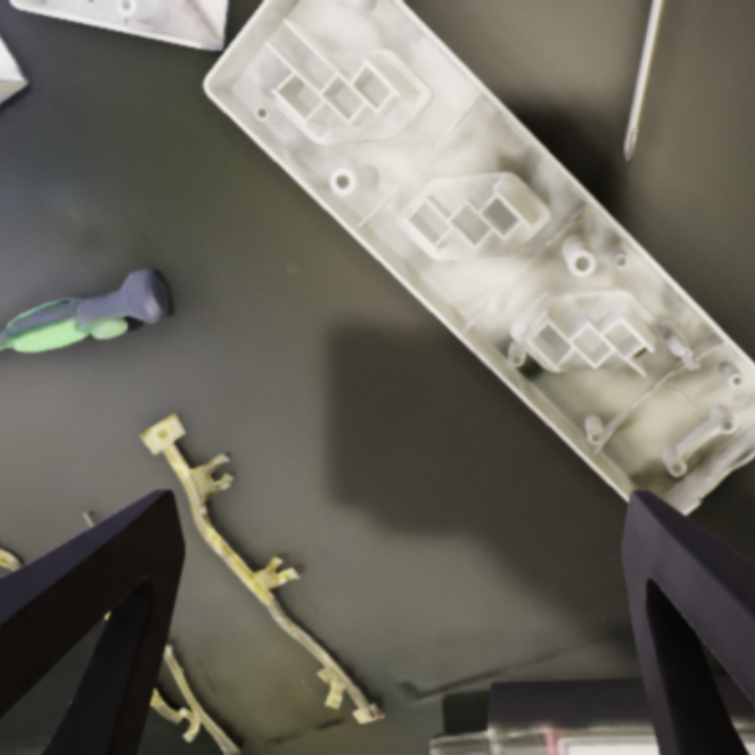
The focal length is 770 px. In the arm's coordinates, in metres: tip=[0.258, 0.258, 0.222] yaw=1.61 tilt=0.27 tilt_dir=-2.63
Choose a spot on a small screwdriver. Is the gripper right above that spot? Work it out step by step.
Small screwdriver: pixel (102, 310)
Going straight down, the gripper lands at: (465, 339)
Gap right in the picture ~ -0.127 m
Gap up in the picture ~ 0.006 m
Picture right, in the arm's axes = (cos(yaw), sin(yaw)) = (cos(1.61), sin(1.61)) = (-0.039, 0.999)
Picture up, in the arm's axes = (-sin(yaw), cos(yaw)) = (-0.999, -0.039)
Move = gap right * picture right + gap up * picture up = -0.127 * (-0.039, 0.999) + 0.006 * (-0.999, -0.039) = (-0.001, -0.127) m
Target = tip + move = (0.258, 0.258) + (-0.001, -0.127) = (0.257, 0.131) m
Distance to move = sqrt((-0.001)**2 + (-0.127)**2) = 0.127 m
Lined up (within 0.02 m)? 0.127 >= 0.02, so no
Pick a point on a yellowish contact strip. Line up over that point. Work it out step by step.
Yellowish contact strip: pixel (163, 432)
Going straight down, the gripper lands at: (465, 339)
Gap right in the picture ~ -0.115 m
Gap up in the picture ~ -0.043 m
Picture right, in the arm's axes = (cos(yaw), sin(yaw)) = (cos(1.61), sin(1.61)) = (-0.039, 0.999)
Picture up, in the arm's axes = (-sin(yaw), cos(yaw)) = (-0.999, -0.039)
Move = gap right * picture right + gap up * picture up = -0.115 * (-0.039, 0.999) + (-0.043) * (-0.999, -0.039) = (0.047, -0.113) m
Target = tip + move = (0.258, 0.258) + (0.047, -0.113) = (0.305, 0.145) m
Distance to move = sqrt(0.047**2 + (-0.113)**2) = 0.122 m
Lined up to begin with (within 0.02 m)? 0.122 >= 0.02, so no
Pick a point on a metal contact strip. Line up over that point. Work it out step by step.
Metal contact strip: pixel (229, 750)
Going straight down, the gripper lands at: (465, 339)
Gap right in the picture ~ -0.099 m
Gap up in the picture ~ -0.184 m
Picture right, in the arm's axes = (cos(yaw), sin(yaw)) = (cos(1.61), sin(1.61)) = (-0.039, 0.999)
Picture up, in the arm's axes = (-sin(yaw), cos(yaw)) = (-0.999, -0.039)
Move = gap right * picture right + gap up * picture up = -0.099 * (-0.039, 0.999) + (-0.184) * (-0.999, -0.039) = (0.188, -0.092) m
Target = tip + move = (0.258, 0.258) + (0.188, -0.092) = (0.446, 0.166) m
Distance to move = sqrt(0.188**2 + (-0.092)**2) = 0.209 m
Lined up to begin with (within 0.02 m)? 0.209 >= 0.02, so no
